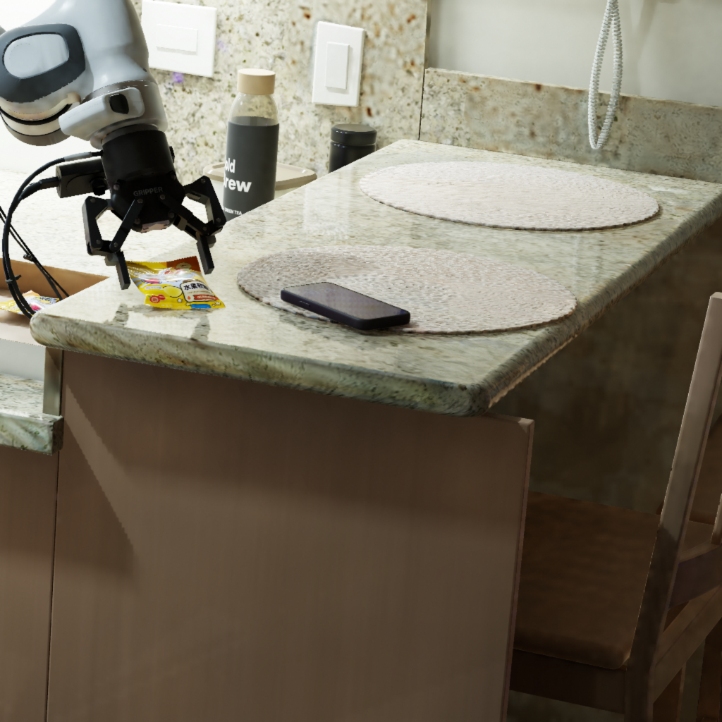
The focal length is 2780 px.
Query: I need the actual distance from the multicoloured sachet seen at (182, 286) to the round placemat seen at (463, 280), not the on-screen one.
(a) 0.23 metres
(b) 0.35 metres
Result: b
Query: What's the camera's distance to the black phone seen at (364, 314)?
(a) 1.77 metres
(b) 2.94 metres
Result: b
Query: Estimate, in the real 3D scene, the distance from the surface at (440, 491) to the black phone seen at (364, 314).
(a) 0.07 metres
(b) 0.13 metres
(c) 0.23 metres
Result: c
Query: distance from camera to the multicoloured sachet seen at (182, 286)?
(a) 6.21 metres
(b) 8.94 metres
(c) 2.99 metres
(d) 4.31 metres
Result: c
